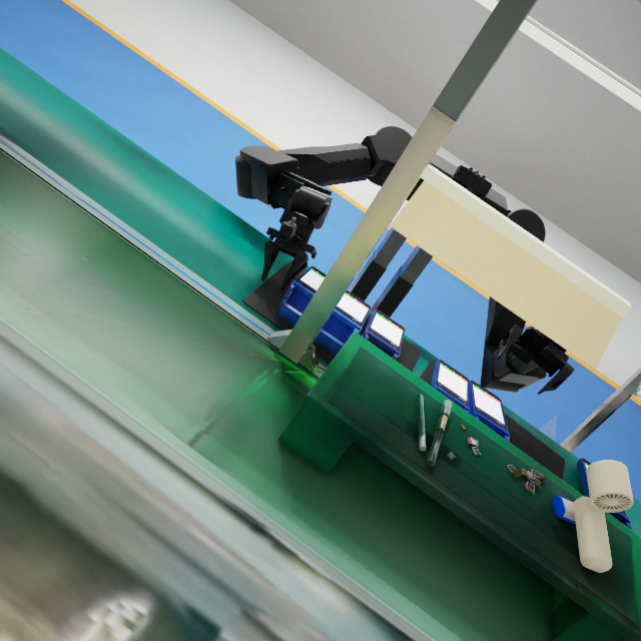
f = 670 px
The blue block at (568, 514) — depth?
[A] 106 centimeters
[B] 71 centimeters
Answer: [A]
The handheld fan at (591, 518) — depth?
[A] 67 centimeters
[B] 103 centimeters
[C] 248 centimeters
[D] 160 centimeters
Answer: [B]
Point (172, 343) — depth?
[A] 109 centimeters
[B] 185 centimeters
[C] 525 centimeters
[D] 311 centimeters
Answer: [A]
Point (35, 220) — depth?
[A] 116 centimeters
[B] 215 centimeters
Answer: [A]
Point (245, 291) — depth?
[A] 131 centimeters
[B] 70 centimeters
Answer: [A]
Point (413, 334) — depth?
[A] 77 centimeters
[B] 309 centimeters
[C] 154 centimeters
Answer: [B]
Which one is deeper in the image, point (439, 543) or point (388, 286)?
[A] point (388, 286)
[B] point (439, 543)
Answer: [A]
